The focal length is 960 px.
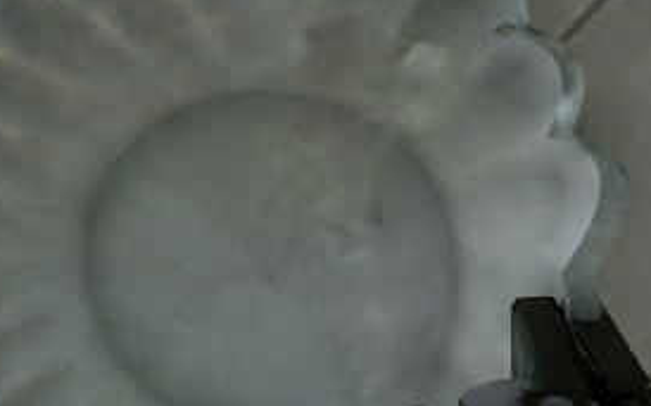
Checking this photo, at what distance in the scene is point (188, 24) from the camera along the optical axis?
178mm

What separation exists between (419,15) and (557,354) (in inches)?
2.47

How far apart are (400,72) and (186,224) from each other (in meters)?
0.061

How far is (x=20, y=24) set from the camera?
0.548 feet

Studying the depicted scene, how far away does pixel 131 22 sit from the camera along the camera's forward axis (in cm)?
17.5

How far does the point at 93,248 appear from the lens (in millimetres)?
217

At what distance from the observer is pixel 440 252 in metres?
0.208

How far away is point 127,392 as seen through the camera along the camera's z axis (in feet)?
0.729

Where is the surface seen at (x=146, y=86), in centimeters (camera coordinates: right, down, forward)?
(-3.5, -2.3, 19.5)

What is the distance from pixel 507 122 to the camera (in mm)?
173

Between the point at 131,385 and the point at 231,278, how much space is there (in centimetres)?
3.6

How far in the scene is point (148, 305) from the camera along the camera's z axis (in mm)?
220

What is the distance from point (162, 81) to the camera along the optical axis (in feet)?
0.636

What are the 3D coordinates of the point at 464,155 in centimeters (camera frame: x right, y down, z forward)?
(2.7, -0.9, 18.9)

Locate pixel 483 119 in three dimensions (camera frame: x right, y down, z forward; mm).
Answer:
(29, -15, 179)
